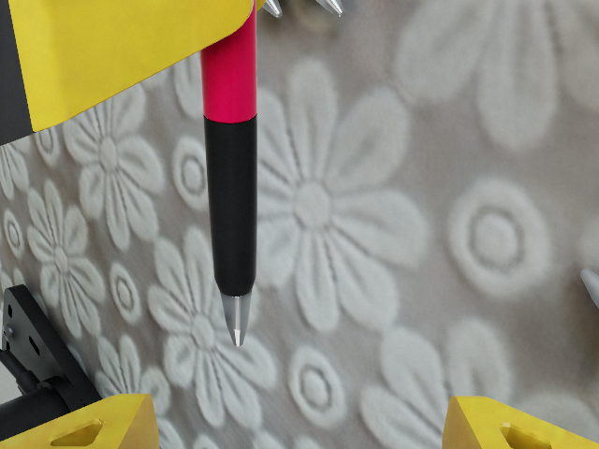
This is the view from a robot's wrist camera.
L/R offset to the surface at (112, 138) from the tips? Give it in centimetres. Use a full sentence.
Taken left-right from the claw, the surface at (112, 138) is located 8.6 centimeters to the left.
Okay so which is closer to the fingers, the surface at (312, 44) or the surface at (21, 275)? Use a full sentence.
For the surface at (312, 44) versus the surface at (21, 275), the item nearer the tool tip is the surface at (312, 44).
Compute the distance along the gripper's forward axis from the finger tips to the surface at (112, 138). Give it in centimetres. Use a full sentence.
The remaining forward travel before the fingers are even with the surface at (112, 138) is 21.8 centimeters.
